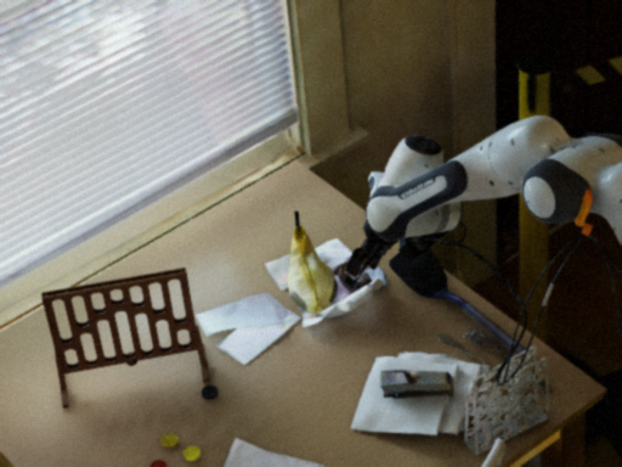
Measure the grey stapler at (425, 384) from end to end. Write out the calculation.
Physical size ≈ 13.2 cm
Opposite edges: (380, 384), (454, 384)
Apparent size = 454 - 380 = 74 px
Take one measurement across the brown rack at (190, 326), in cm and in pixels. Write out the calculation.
Physical size ≈ 26.1 cm
Opposite edges: (54, 350), (195, 323)
Apparent size = √((195 - 54)² + (350 - 323)²) = 144 px
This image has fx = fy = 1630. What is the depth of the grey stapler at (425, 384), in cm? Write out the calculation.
Distance from the camera = focal length · physical size / apparent size = 1630 · 13.2 / 74 = 290.8 cm
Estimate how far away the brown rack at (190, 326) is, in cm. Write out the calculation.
Distance from the camera = focal length · physical size / apparent size = 1630 · 26.1 / 144 = 295.4 cm
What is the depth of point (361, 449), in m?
2.906
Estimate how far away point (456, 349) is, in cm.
306.7
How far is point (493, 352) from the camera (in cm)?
305.4
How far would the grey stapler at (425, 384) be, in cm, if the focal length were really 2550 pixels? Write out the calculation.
Distance from the camera = focal length · physical size / apparent size = 2550 · 13.2 / 74 = 454.9 cm
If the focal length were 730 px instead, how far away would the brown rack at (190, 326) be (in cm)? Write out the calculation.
Distance from the camera = focal length · physical size / apparent size = 730 · 26.1 / 144 = 132.3 cm
